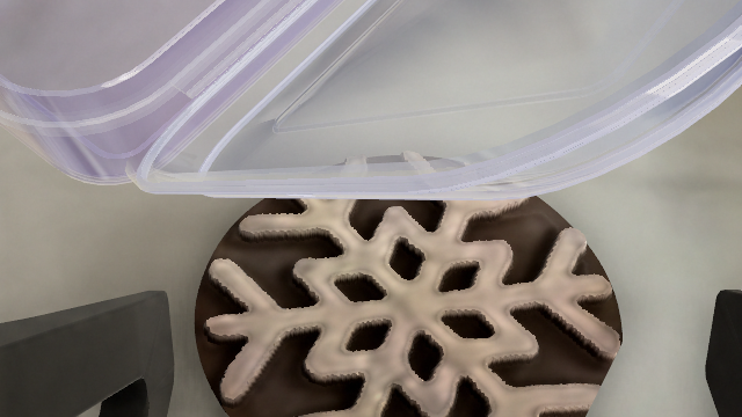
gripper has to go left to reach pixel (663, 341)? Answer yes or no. No.
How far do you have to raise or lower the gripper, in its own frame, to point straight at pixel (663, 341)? Down 0.6 inches.
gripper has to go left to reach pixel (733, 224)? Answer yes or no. No.
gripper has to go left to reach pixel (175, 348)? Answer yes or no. Yes.
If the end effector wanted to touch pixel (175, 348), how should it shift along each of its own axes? Left 1.7 inches, down 0.6 inches, forward 0.8 inches.
